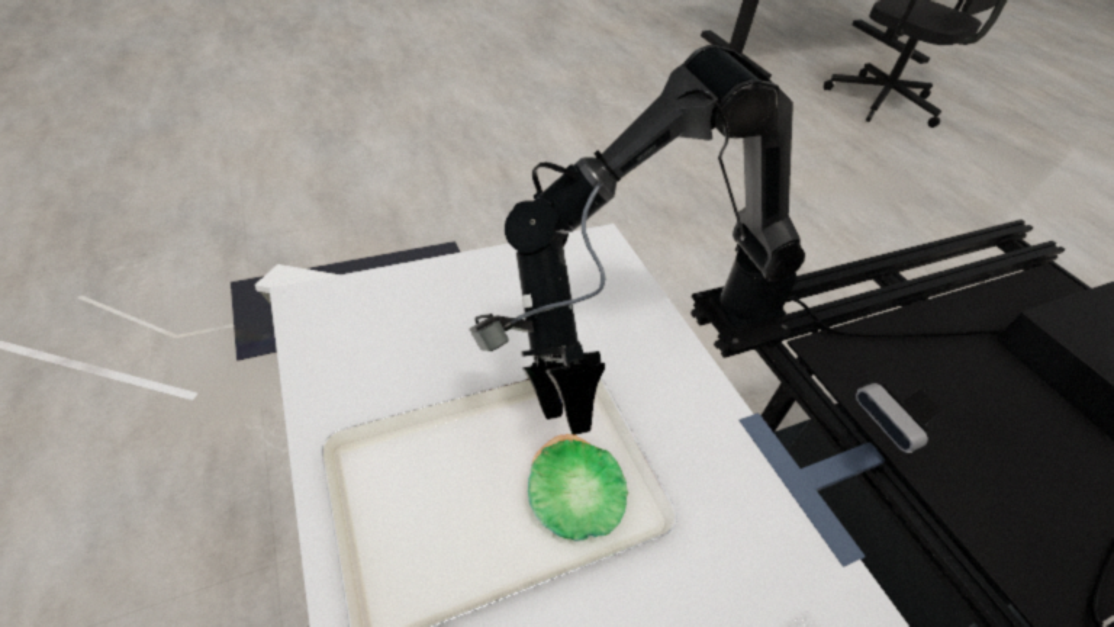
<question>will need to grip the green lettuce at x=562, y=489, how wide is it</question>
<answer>I'd say 116 mm.</answer>
